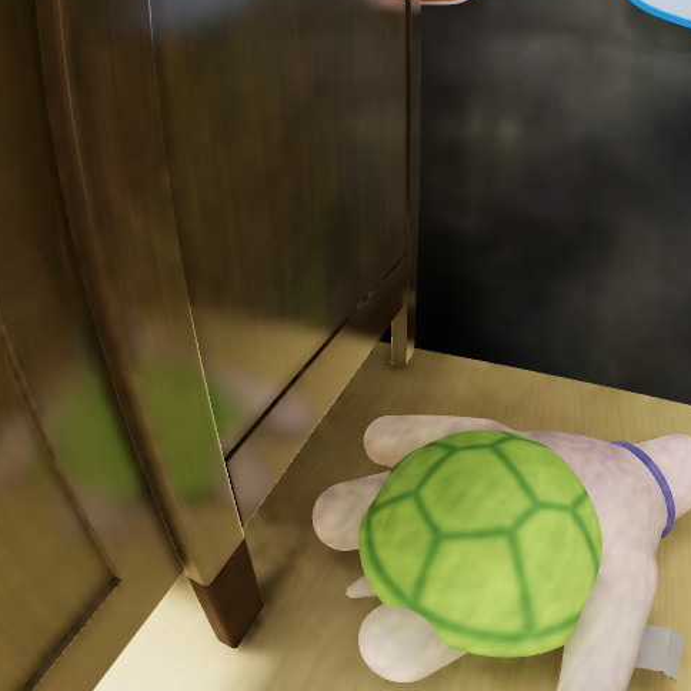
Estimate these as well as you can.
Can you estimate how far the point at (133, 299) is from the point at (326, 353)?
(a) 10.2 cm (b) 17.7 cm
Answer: (b) 17.7 cm
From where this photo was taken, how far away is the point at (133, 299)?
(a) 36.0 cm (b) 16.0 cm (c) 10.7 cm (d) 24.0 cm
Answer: (b) 16.0 cm
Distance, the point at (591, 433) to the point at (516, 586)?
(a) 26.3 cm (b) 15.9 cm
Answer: (a) 26.3 cm
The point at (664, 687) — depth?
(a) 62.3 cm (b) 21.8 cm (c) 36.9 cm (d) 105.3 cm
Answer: (b) 21.8 cm
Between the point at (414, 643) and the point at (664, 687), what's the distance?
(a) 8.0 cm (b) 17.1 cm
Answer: (b) 17.1 cm
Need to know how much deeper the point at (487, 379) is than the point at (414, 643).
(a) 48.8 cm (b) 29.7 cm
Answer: (b) 29.7 cm
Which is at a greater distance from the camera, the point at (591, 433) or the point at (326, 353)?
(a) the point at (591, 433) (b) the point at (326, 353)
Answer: (a) the point at (591, 433)
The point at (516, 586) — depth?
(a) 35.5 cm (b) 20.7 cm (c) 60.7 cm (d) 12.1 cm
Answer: (b) 20.7 cm
